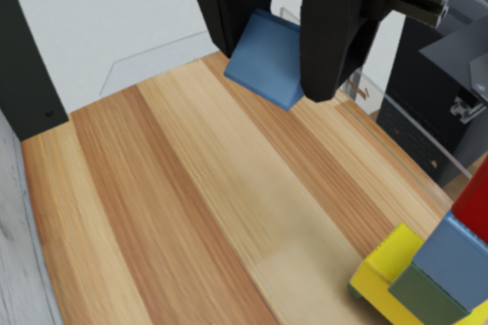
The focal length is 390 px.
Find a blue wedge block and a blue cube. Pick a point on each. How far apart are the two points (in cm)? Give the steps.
Blue wedge block: pixel (272, 52), depth ≈ 12.9 cm
Blue cube: pixel (471, 282), depth ≈ 9.5 cm
Difference across the image ≈ 9.2 cm
Depth difference = 12.9 − 9.5 = 3.4 cm
Straight-line distance = √(difference across the image² + depth difference²) = √(9.2² + 3.4²) = 9.8 cm
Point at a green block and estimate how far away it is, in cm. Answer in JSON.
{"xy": [434, 305], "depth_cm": 11.5}
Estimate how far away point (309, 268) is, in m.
0.206
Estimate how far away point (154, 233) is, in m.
0.228
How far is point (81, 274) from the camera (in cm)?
21.0
